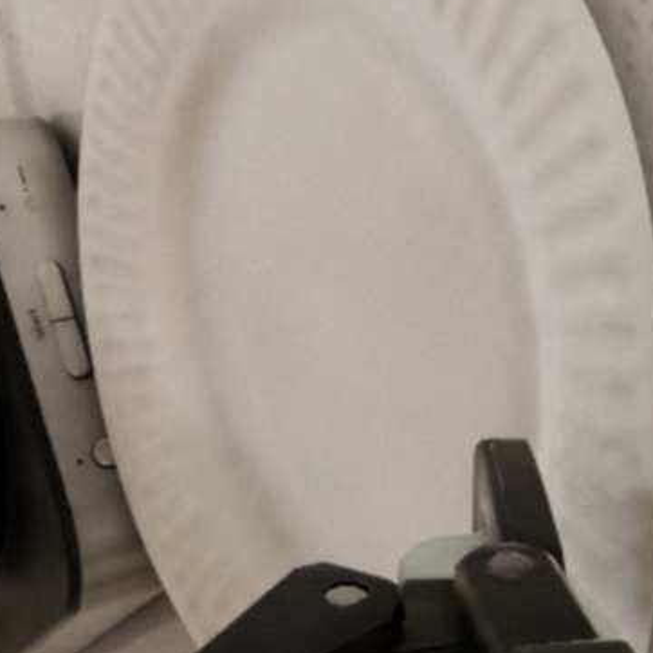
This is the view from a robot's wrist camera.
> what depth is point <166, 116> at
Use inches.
11
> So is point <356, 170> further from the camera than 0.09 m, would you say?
Yep
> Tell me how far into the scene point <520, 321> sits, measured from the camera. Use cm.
19
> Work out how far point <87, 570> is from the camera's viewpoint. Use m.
0.33
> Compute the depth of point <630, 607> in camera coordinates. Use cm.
16
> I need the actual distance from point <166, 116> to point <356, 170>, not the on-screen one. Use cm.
8
